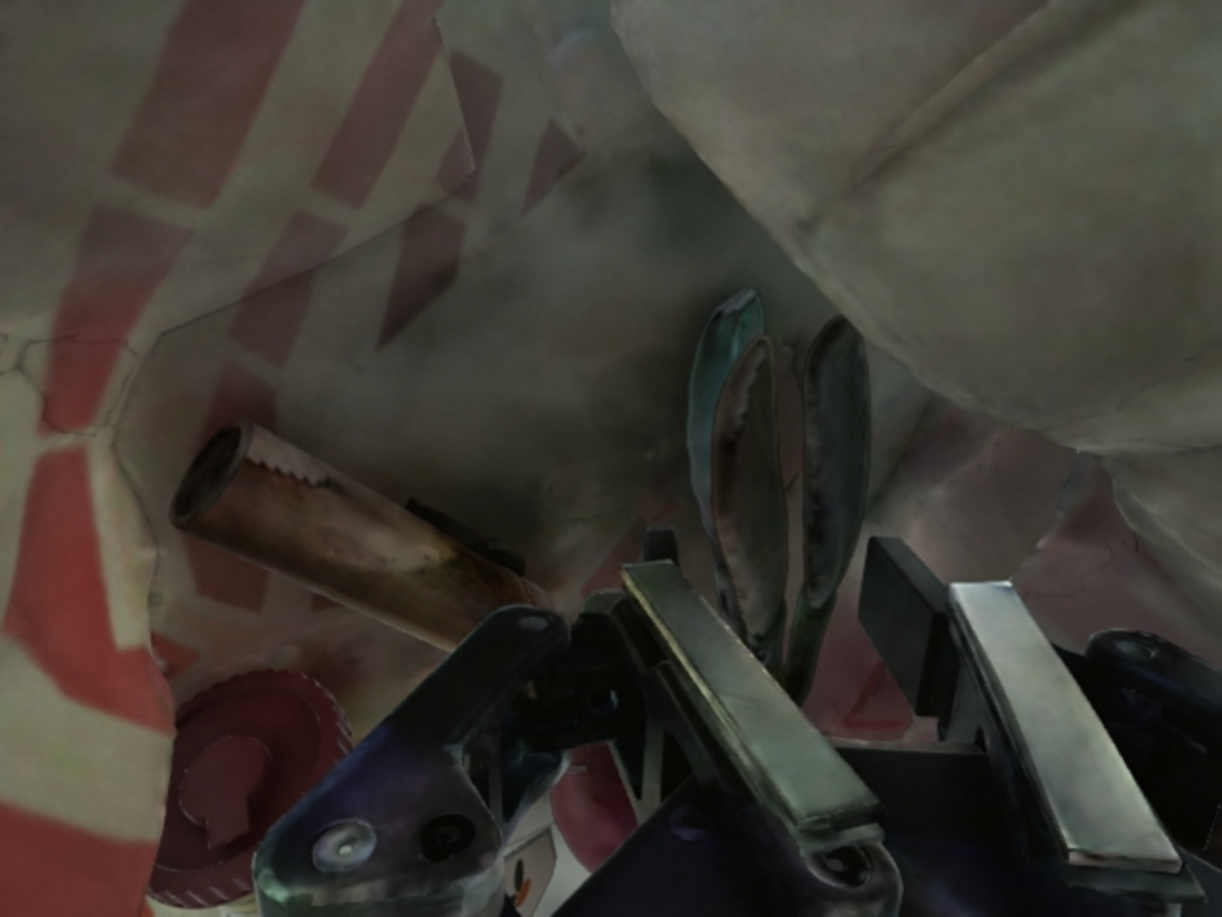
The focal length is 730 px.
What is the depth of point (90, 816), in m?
0.12
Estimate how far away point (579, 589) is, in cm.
21.8
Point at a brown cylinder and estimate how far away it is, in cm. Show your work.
Position in the image: (302, 526)
Opposite edges: (340, 603), (389, 500)
Apparent size = √((389 − 340)² + (603 − 500)²) = 114 px
True size ≈ 2.4 cm
Depth = focal length × true size ÷ apparent size = 730 × 2.4 ÷ 114 = 15.4 cm
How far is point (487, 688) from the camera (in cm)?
9.9
